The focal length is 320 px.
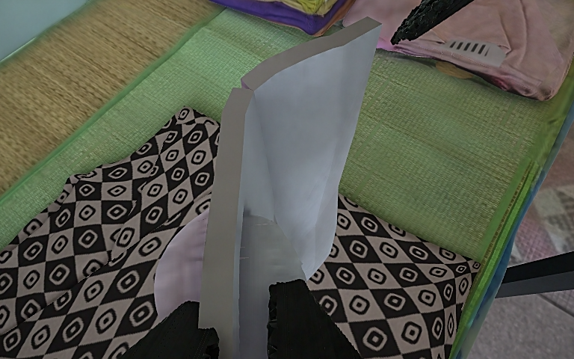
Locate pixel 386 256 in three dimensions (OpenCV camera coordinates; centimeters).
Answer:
(12.7, 9.9, 40.3)

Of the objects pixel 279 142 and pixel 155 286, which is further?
pixel 279 142

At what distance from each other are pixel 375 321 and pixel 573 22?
1.973 ft

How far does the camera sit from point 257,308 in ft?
0.226

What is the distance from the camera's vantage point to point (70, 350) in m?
0.368

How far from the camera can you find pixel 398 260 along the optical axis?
0.401 metres

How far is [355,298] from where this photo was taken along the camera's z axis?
15.08 inches

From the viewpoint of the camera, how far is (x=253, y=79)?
9.0 cm

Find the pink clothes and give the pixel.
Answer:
[381, 43]

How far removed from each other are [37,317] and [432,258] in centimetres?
49.2

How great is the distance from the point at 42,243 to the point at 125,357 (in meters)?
0.480

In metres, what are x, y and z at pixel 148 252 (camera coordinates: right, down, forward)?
(-0.182, 0.095, 0.413)

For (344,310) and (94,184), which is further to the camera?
(94,184)

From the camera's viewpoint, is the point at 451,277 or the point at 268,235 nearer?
the point at 268,235

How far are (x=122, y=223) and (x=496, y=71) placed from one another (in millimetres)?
606

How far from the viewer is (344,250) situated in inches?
16.04

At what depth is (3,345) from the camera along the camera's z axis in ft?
1.219

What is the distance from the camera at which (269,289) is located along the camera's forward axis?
0.231 feet
